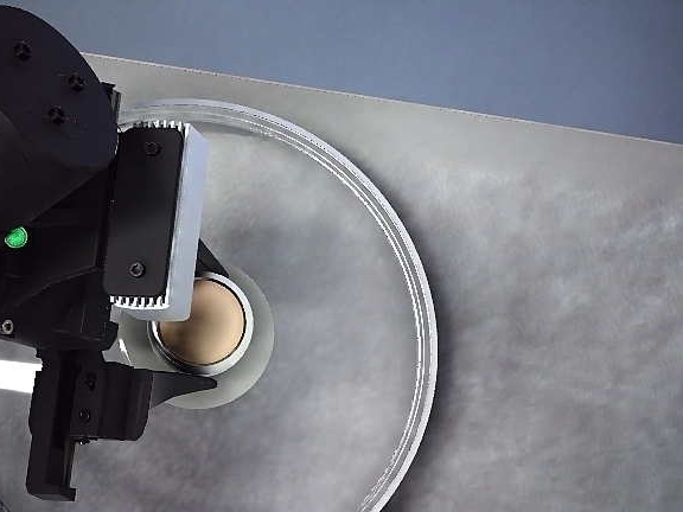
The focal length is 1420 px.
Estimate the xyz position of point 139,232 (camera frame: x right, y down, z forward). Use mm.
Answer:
(-68, -8, 479)

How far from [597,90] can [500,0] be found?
144mm

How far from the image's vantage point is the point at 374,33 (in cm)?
153.1

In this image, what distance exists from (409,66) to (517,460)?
0.884 m

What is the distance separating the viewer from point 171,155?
0.483 m

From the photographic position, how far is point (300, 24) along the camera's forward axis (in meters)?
1.526

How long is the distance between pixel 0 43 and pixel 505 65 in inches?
45.10

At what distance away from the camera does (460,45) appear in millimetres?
1538

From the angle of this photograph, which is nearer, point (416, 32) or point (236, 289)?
point (236, 289)

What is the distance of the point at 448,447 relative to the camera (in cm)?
69.6

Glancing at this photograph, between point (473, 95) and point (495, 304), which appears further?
point (473, 95)

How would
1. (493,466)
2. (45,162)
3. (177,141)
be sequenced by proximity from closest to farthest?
(45,162)
(177,141)
(493,466)

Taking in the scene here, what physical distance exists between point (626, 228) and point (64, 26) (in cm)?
92.0

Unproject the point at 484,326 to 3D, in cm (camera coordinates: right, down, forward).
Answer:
(7.1, 3.5, 70.9)

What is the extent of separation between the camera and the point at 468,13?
1.546 meters

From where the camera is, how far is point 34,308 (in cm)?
50.7

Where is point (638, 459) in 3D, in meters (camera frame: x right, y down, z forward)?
(0.147, 0.101, 0.703)

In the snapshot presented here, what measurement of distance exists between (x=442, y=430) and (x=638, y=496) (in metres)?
0.102

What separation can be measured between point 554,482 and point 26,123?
369 mm

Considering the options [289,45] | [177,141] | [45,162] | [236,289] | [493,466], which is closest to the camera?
[45,162]

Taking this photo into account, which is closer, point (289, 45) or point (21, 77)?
point (21, 77)

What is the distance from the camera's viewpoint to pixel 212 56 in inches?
59.44

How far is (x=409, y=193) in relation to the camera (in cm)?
71.9
